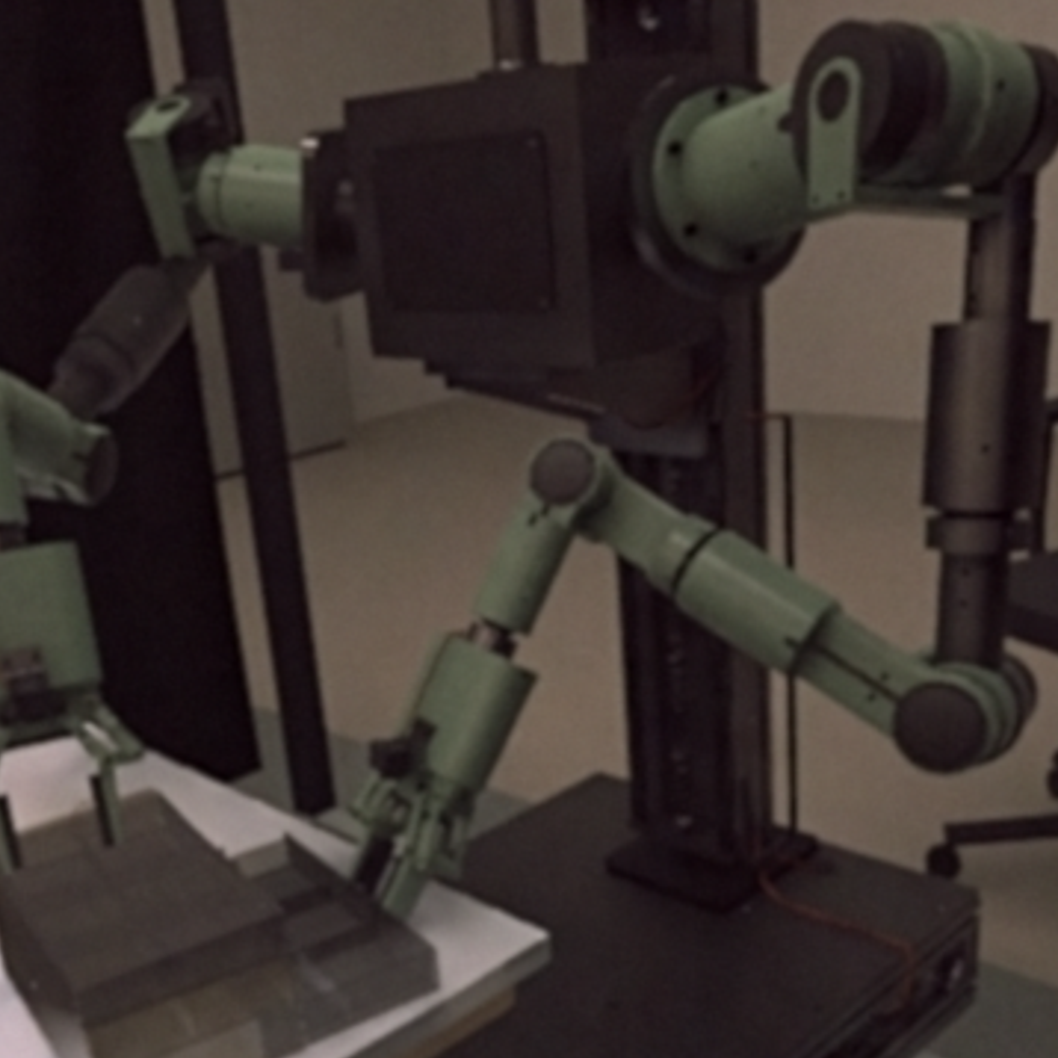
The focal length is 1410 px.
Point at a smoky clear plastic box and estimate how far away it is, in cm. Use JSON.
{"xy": [261, 973], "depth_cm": 84.4}
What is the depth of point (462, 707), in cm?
97.7
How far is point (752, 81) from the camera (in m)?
1.044
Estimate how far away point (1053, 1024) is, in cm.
185.9
